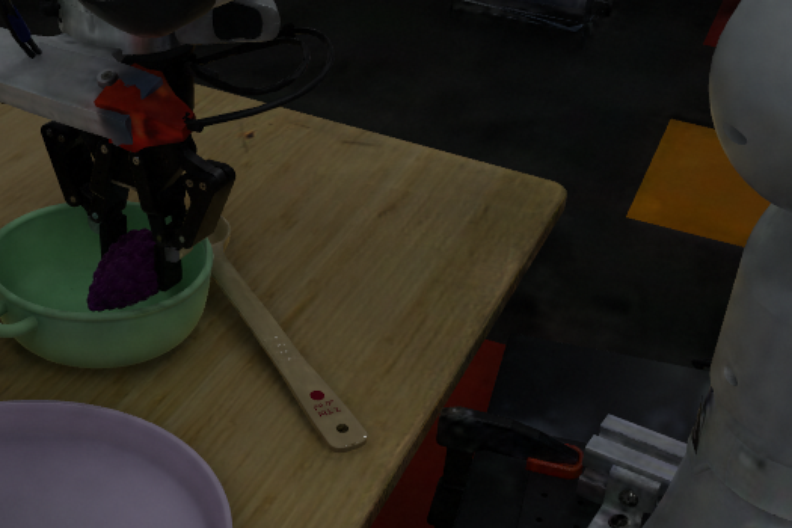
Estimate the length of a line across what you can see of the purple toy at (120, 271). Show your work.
Physical size ≈ 5.0 cm
Edge pixels: (118, 238), (123, 307)
Size in pixels = √((123 - 118)² + (307 - 238)²) = 69 px
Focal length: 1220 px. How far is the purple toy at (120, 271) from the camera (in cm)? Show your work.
Distance = focal length · physical size / size in pixels = 1220 · 5.0 / 69 = 88.4 cm
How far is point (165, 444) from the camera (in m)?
0.763
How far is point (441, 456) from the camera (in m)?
2.066
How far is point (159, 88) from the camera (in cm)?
68.2
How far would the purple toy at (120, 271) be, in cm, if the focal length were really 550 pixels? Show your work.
Distance = focal length · physical size / size in pixels = 550 · 5.0 / 69 = 39.9 cm
